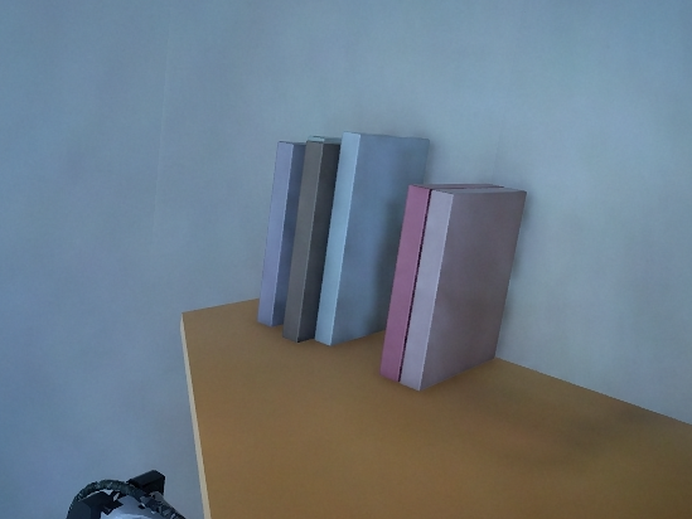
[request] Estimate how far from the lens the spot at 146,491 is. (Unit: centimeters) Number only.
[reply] 73.0
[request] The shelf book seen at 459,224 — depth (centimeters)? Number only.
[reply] 72.4
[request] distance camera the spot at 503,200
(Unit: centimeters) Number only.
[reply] 79.0
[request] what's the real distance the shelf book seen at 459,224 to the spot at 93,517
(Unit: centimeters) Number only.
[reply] 44.6
